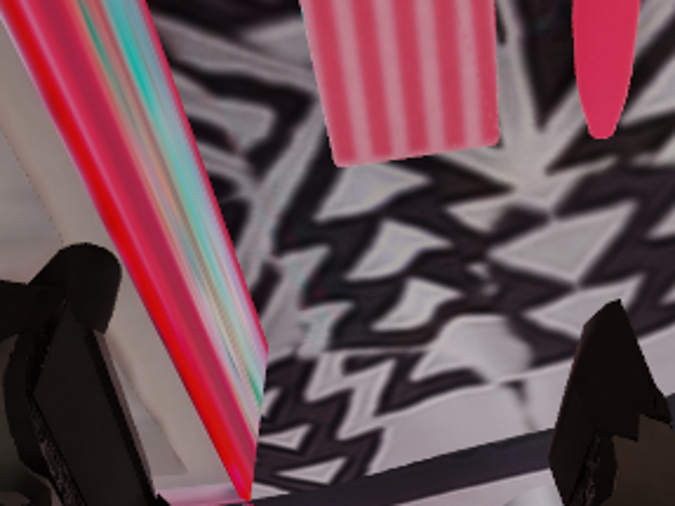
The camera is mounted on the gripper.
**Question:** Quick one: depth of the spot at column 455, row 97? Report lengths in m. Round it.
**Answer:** 0.17 m

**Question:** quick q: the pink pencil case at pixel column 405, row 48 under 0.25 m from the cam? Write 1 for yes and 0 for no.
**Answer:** 1

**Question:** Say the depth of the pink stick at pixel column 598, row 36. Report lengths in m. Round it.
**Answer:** 0.16 m

